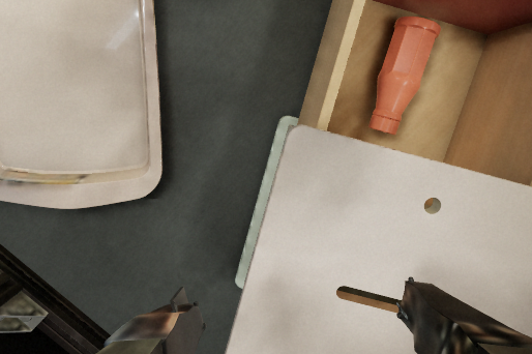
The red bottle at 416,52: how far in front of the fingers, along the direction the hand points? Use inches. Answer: About 4.9 inches.
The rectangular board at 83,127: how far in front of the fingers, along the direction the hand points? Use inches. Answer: About 6.4 inches.
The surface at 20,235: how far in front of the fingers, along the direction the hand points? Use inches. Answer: About 6.5 inches.
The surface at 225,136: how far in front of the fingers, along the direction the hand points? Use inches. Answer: About 6.5 inches.
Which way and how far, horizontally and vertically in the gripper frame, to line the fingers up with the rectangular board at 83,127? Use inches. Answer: Left by 6.0 inches / up by 1.7 inches.
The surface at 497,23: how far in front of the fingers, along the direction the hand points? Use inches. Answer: About 5.1 inches.
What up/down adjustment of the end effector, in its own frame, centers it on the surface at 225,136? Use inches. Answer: Up by 1.4 inches.
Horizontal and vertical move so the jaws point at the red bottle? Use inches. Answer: Right by 3.4 inches / up by 3.7 inches.
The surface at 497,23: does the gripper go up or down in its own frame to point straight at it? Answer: Up.
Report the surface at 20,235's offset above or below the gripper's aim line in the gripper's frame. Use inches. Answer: Down by 1.8 inches.
